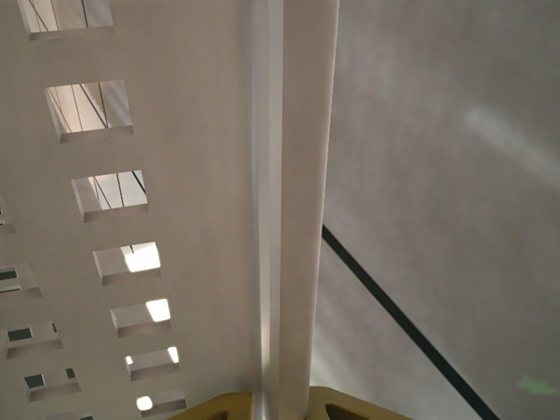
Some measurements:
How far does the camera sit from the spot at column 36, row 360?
The z-distance from the camera to the spot at column 36, row 360 is 7.3 cm.

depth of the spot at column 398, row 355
The camera's distance to the spot at column 398, row 355 comes out to 10.7 cm.

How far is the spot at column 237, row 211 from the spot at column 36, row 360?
The Euclidean distance from the spot at column 237, row 211 to the spot at column 36, row 360 measures 3.5 cm.

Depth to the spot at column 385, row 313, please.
The depth at the spot at column 385, row 313 is 10.7 cm.

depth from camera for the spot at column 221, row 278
The depth at the spot at column 221, row 278 is 7.2 cm.

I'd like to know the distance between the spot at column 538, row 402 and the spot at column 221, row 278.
The segment joining the spot at column 538, row 402 and the spot at column 221, row 278 has a length of 4.8 cm.

